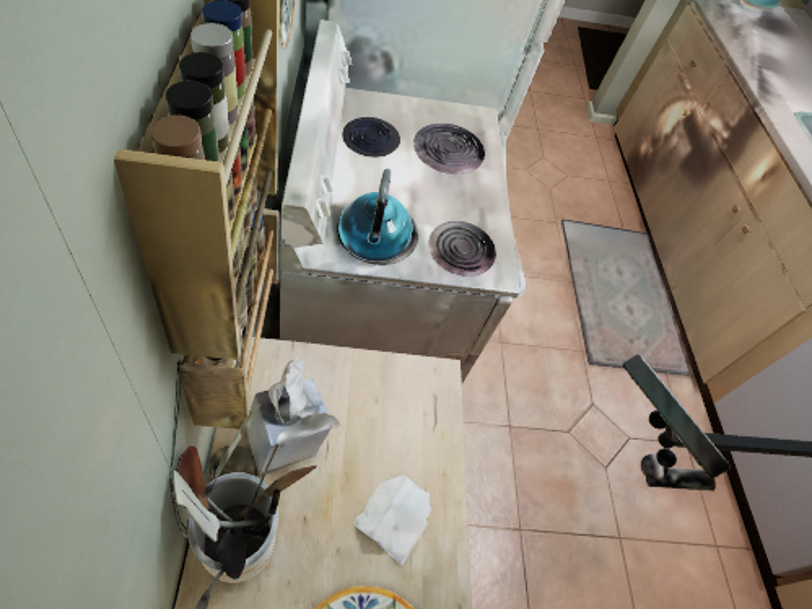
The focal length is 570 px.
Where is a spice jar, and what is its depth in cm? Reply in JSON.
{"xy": [186, 145], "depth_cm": 51.1}
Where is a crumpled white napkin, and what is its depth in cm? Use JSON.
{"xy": [407, 503], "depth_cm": 113.6}
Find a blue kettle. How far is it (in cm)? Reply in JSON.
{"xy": [368, 232], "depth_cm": 144.3}
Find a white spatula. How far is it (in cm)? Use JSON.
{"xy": [207, 526], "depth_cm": 88.2}
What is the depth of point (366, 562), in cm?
107.3
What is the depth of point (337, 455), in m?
1.188
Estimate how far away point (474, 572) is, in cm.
190.5
